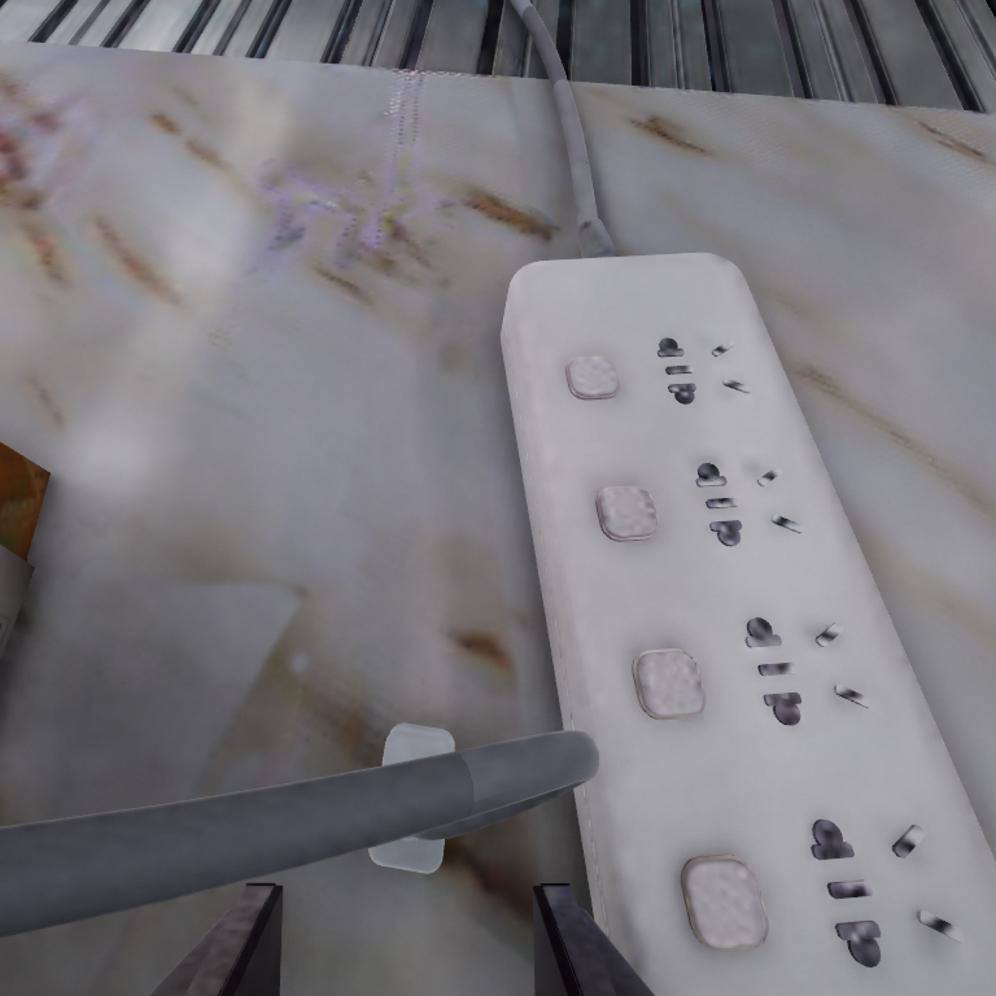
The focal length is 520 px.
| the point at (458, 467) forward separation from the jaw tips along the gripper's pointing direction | 7cm |
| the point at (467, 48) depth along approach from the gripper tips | 14cm |
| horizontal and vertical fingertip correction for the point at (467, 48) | 2cm to the right / 34cm up |
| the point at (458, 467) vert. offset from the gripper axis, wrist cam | 10cm up |
